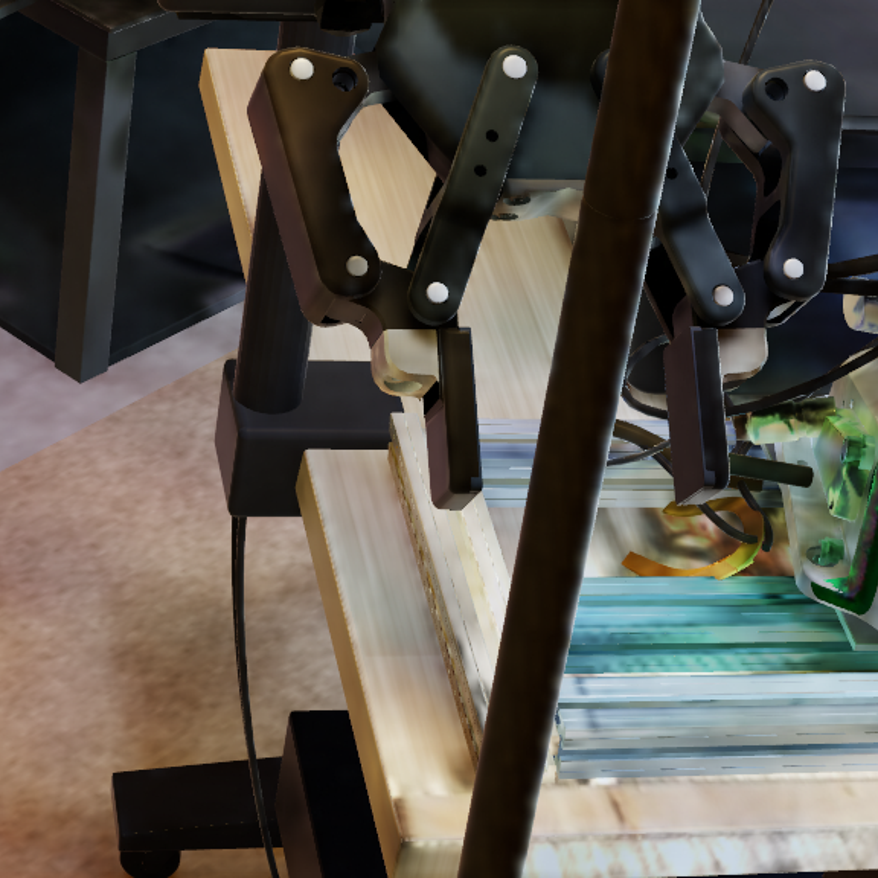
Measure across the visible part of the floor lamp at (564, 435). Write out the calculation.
Actual size: about 1.5 cm
Endpoints: (539, 430), (609, 445)
Size in pixels = sqrt((609 - 539)^2 + (445 - 430)^2) = 72 px
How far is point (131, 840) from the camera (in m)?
2.12
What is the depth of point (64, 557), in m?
2.52
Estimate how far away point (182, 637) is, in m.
2.46
